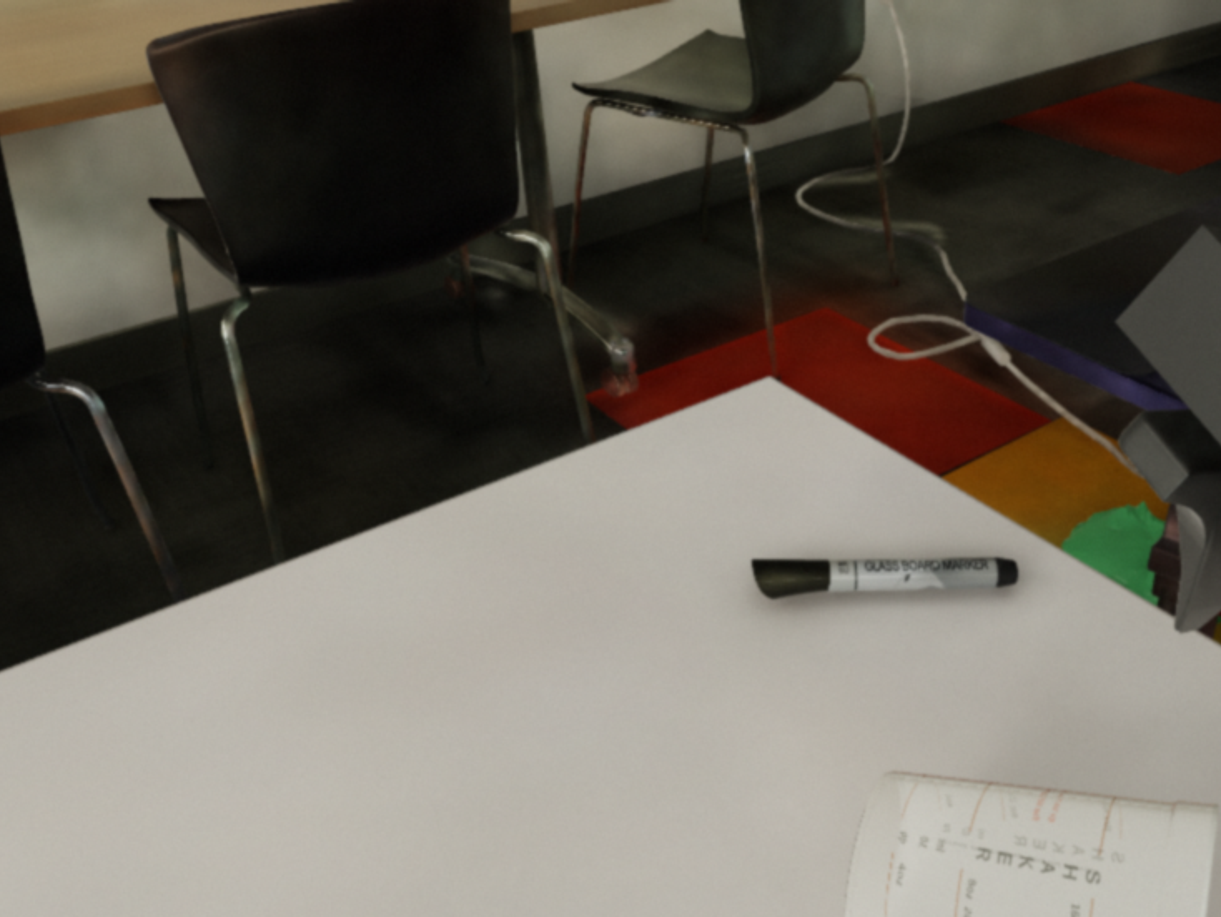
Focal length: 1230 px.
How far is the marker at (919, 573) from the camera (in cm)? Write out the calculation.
Real size ≈ 9.6 cm
Edge pixels: (830, 575), (1017, 572)
Size in the image = √((1017 - 830)² + (575 - 572)²) = 187 px
Distance = focal length × real size / size in the image = 1230 × 9.6 / 187 = 63.1 cm
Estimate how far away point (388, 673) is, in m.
0.598
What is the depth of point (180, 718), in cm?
57.6
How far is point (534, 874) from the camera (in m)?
0.494
